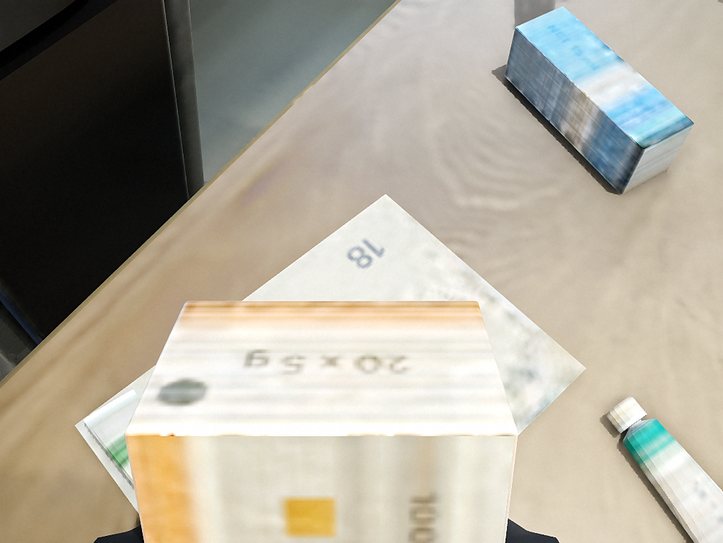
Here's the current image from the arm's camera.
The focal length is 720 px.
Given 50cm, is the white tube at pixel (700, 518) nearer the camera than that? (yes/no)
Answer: yes
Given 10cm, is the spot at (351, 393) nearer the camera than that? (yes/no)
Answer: no
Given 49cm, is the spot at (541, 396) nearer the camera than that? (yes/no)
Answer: yes
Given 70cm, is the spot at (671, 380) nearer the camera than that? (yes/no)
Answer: yes
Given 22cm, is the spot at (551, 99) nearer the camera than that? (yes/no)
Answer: no
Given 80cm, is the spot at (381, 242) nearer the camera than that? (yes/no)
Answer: yes
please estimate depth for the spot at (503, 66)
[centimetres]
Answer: 49.2
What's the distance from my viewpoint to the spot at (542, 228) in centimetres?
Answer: 42.4
